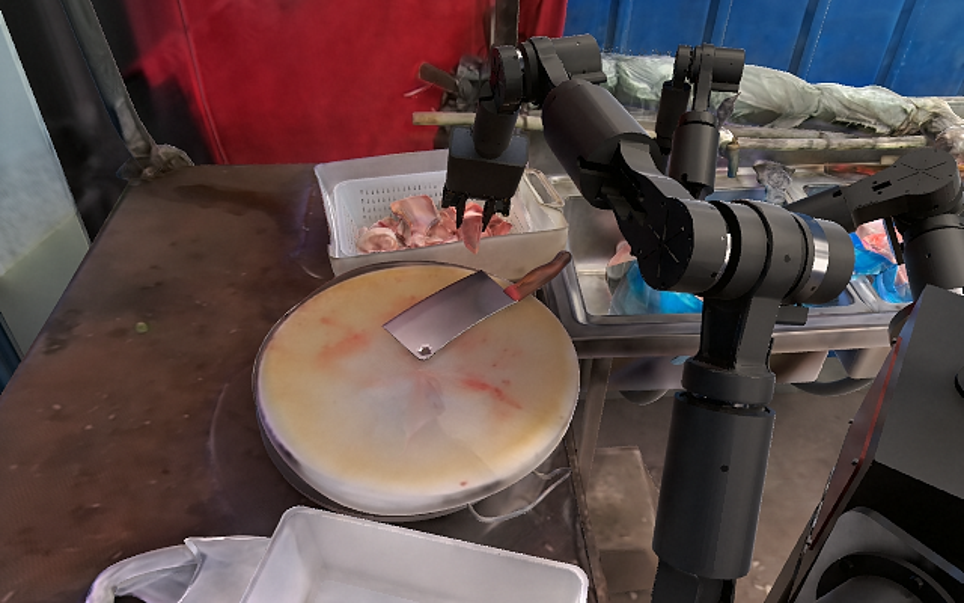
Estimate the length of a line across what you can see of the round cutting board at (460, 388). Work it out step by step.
True size ≈ 40.9 cm
Opposite edges: (254, 388), (579, 388)
Size in the image = 579 − 254 = 325 px
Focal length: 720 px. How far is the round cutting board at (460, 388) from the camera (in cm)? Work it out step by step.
Depth = focal length × true size ÷ size in the image = 720 × 40.9 ÷ 325 = 90.6 cm
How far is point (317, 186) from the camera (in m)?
1.492
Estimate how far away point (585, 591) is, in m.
0.704
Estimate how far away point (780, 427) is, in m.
2.114
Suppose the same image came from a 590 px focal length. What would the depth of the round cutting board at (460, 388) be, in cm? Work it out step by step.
Depth = focal length × true size ÷ size in the image = 590 × 40.9 ÷ 325 = 74.2 cm
